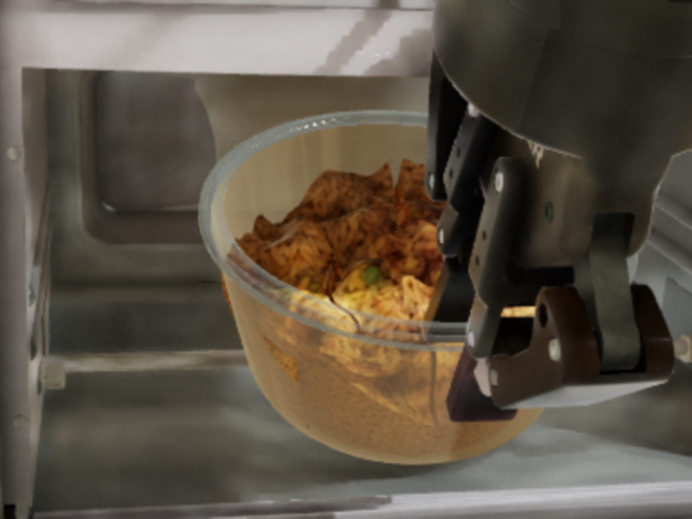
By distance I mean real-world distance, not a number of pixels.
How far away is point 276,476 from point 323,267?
8.2 centimetres

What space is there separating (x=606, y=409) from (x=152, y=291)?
204mm

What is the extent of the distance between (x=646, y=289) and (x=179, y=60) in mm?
156

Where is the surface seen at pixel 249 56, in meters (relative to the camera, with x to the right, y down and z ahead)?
(-0.029, -0.061, 0.360)

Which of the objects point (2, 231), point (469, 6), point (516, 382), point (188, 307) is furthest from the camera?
point (188, 307)

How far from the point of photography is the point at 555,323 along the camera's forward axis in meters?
0.273

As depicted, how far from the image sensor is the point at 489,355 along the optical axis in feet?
1.094

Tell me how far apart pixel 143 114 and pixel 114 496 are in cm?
20.9

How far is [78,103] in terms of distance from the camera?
1.685 feet

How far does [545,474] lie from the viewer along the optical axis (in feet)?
1.415

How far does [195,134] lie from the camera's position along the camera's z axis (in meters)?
0.556

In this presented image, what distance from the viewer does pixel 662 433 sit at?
46.5 centimetres

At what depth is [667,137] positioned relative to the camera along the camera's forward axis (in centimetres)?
25.9

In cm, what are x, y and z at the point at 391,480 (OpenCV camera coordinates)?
(1.6, 7.8, 42.2)

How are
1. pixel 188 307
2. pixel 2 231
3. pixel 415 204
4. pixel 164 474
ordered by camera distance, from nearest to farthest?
pixel 2 231, pixel 164 474, pixel 415 204, pixel 188 307

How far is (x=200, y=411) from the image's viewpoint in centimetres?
46.4

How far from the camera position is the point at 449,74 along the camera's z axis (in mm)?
273

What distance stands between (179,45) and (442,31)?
0.362ft

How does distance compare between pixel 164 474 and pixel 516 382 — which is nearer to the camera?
pixel 516 382

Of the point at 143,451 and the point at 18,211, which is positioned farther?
the point at 143,451

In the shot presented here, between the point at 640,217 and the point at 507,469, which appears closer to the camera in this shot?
the point at 640,217

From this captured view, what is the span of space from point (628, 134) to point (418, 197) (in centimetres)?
22.7

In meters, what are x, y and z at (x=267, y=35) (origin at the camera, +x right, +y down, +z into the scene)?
(-0.024, -0.068, 0.361)
